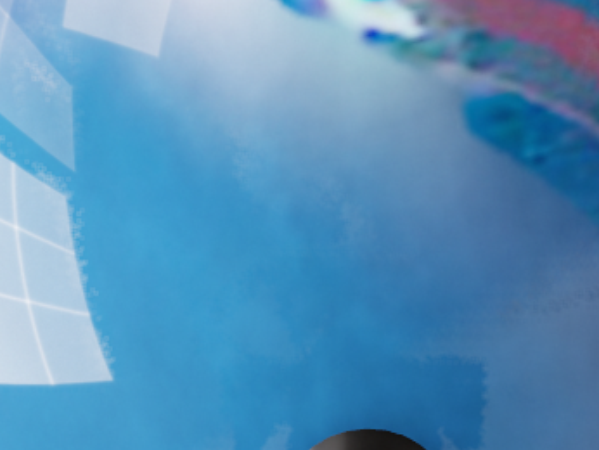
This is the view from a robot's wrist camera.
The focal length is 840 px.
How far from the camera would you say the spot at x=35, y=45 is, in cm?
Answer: 18.3 cm.
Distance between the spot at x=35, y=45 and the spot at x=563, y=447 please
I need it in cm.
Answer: 13.8 cm.
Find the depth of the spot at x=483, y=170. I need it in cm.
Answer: 16.3 cm.
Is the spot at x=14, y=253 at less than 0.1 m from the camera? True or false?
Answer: False.
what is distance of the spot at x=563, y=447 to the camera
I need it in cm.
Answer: 16.8 cm.
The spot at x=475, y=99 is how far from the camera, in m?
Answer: 0.165 m.
